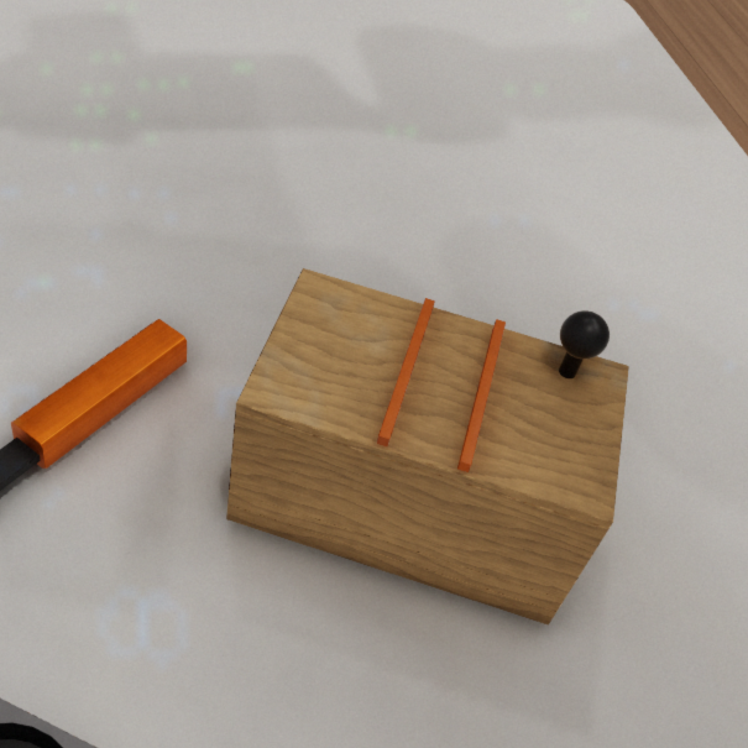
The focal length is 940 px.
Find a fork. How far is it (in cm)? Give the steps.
Pixel: (151, 359)
Edges: (19, 416), (51, 464)
Span in pixels = √((51 − 19)² + (464 − 416)²) = 58 px
True span ≈ 1.7 cm
Distance = focal length × true span ÷ span in pixels = 940 × 1.7 ÷ 58 = 27.6 cm
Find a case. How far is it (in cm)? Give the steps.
Pixel: (448, 501)
Edges: (254, 365), (616, 483)
Span in pixels = √((616 − 254)² + (483 − 365)²) = 381 px
True span ≈ 9.8 cm
Distance = focal length × true span ÷ span in pixels = 940 × 9.8 ÷ 381 = 24.2 cm
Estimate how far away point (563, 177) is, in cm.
42.4
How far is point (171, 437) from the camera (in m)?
0.296
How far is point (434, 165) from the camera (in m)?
0.417
